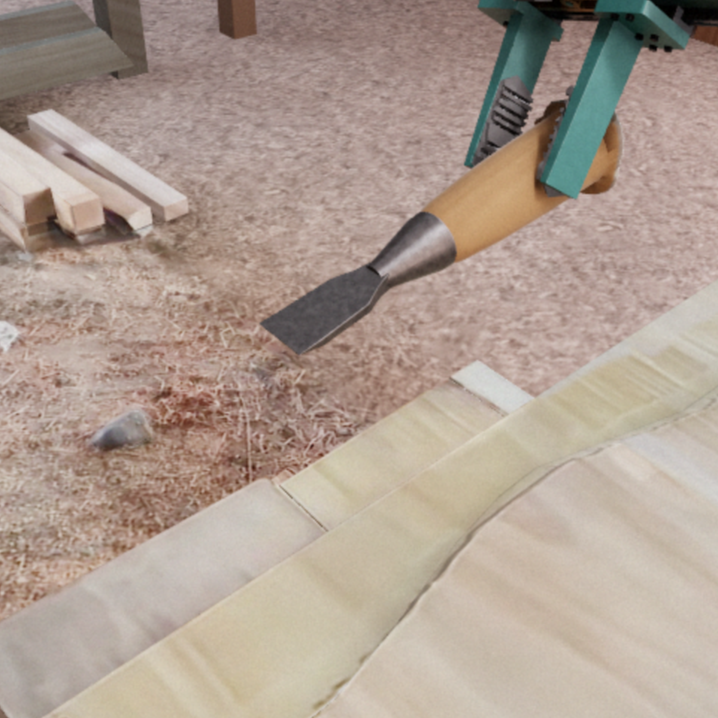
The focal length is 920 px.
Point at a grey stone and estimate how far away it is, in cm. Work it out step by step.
Position in the image: (135, 423)
Edges: (99, 449), (146, 421)
Apparent span = √((146 - 99)² + (449 - 421)²) = 55 px
Physical span ≈ 8.5 cm
Distance = focal length × physical span / apparent span = 920 × 8.5 / 55 = 142.2 cm
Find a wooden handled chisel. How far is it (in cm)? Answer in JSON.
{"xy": [478, 193], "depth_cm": 40.5}
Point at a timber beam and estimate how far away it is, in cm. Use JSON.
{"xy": [11, 230], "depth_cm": 194.5}
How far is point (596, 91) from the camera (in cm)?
40.7
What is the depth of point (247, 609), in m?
0.355
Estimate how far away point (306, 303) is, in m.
0.383
